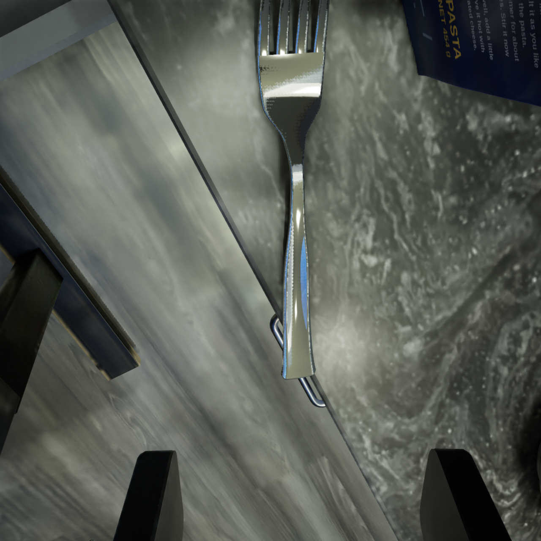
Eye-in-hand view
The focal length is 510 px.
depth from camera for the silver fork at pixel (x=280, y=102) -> Approx. 8 inches.
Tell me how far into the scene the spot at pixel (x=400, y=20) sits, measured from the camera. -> Approx. 7 inches.
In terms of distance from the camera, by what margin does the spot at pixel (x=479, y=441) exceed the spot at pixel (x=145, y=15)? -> Approx. 5 inches.
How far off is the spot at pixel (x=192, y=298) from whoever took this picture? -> Approx. 48 inches.
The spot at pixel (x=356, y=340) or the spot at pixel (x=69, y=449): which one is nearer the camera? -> The spot at pixel (x=356, y=340).
